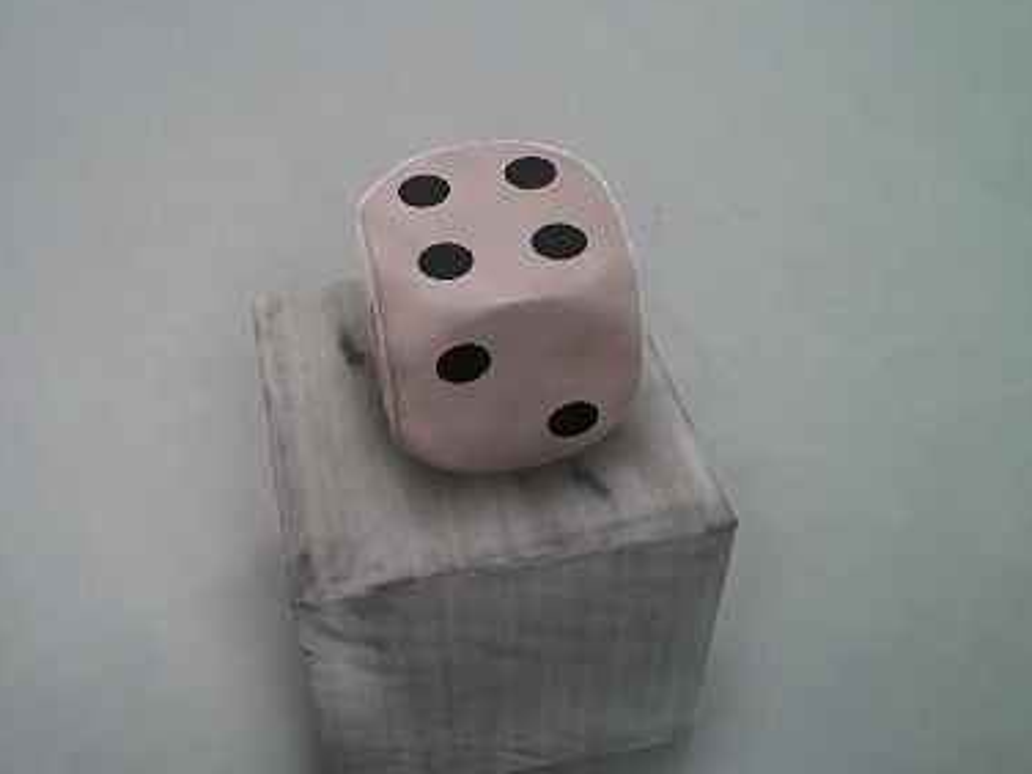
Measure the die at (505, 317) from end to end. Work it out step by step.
Physical size ~ 3.6 cm
Endpoints: (476, 143), (530, 465)
Size in the image = sqrt((530 - 476)**2 + (465 - 143)**2) = 326 px
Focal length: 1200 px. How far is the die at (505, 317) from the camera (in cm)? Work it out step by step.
Distance from the camera = focal length * physical size / size in the image = 1200 * 3.6 / 326 = 13.3 cm
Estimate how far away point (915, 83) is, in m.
0.256
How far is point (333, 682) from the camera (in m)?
0.136
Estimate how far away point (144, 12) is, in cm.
31.1
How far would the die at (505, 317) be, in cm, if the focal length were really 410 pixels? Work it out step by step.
Distance from the camera = focal length * physical size / size in the image = 410 * 3.6 / 326 = 4.5 cm
